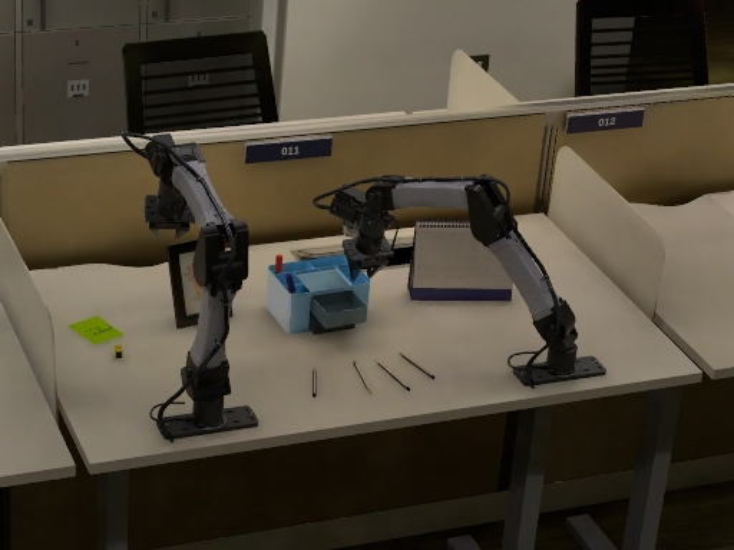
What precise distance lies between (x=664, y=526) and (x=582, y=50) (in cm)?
150.7

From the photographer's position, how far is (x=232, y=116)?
558.8cm

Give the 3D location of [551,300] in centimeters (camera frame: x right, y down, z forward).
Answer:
(39.2, 5.3, 422.5)

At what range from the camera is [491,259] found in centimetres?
452.9

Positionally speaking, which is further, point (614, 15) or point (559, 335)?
point (614, 15)

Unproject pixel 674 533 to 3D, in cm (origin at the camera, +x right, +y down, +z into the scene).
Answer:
(84.7, 71.2, 546.0)

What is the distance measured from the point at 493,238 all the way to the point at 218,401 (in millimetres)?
689

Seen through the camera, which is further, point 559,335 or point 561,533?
point 561,533

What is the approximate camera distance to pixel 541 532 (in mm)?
5419

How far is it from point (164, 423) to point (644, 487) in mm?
1564

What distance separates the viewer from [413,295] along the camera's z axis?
14.886 feet

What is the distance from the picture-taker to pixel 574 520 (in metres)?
5.426

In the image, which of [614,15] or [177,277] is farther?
[614,15]

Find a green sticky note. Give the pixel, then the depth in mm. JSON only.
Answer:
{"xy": [102, 333], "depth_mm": 4300}

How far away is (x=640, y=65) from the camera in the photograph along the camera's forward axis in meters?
6.130

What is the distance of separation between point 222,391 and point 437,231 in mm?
764

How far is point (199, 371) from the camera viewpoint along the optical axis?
388.1cm

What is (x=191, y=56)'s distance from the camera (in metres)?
5.517
